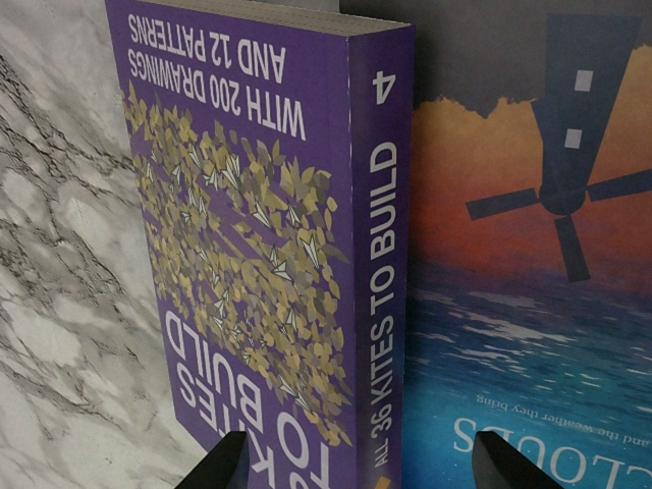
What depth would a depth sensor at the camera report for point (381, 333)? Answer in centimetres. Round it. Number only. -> 16
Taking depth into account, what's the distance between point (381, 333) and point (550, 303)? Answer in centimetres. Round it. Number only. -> 5
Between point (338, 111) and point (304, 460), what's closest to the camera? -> point (338, 111)
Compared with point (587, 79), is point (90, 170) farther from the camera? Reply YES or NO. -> YES.
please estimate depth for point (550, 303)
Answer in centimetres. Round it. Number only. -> 16
